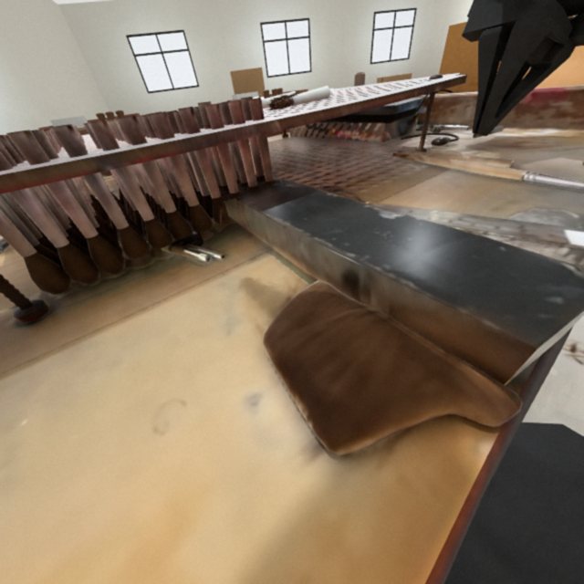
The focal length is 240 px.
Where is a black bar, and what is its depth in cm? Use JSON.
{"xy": [494, 294], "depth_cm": 6.7}
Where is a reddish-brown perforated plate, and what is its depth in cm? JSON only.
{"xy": [192, 173], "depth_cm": 16.0}
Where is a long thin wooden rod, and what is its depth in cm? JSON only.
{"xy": [475, 166], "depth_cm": 19.6}
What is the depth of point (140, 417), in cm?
7.2
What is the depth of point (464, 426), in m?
0.061
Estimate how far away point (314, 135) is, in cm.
41.1
